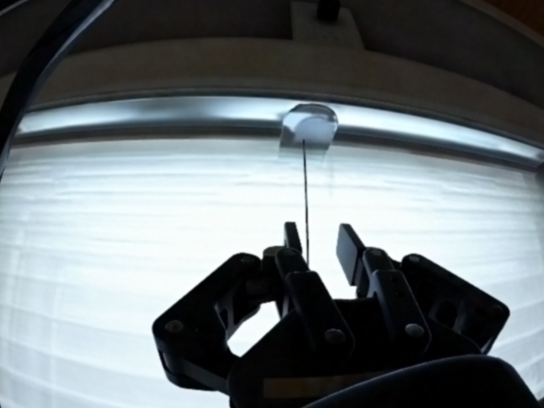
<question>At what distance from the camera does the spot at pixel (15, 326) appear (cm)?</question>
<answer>The depth of the spot at pixel (15, 326) is 15.2 centimeters.</answer>
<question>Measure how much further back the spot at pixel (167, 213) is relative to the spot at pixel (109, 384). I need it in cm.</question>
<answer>From the camera, the spot at pixel (167, 213) is more distant than the spot at pixel (109, 384) by 6.6 centimeters.</answer>
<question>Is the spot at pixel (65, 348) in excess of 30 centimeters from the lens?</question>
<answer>nope</answer>
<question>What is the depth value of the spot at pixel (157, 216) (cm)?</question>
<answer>The distance from the camera to the spot at pixel (157, 216) is 21.0 centimeters.</answer>
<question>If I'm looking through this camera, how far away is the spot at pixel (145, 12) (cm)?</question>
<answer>The camera's distance to the spot at pixel (145, 12) comes out to 29.2 centimeters.</answer>
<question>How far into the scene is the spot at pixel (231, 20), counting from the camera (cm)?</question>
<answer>The estimated depth of the spot at pixel (231, 20) from the camera is 28.3 centimeters.</answer>
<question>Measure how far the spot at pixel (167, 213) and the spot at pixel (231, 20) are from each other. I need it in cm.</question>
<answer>The distance separating the spot at pixel (167, 213) and the spot at pixel (231, 20) is roughly 23.5 centimeters.</answer>
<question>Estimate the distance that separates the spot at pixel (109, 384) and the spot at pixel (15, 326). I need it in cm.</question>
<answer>The direct distance between the spot at pixel (109, 384) and the spot at pixel (15, 326) works out to 10.3 centimeters.</answer>
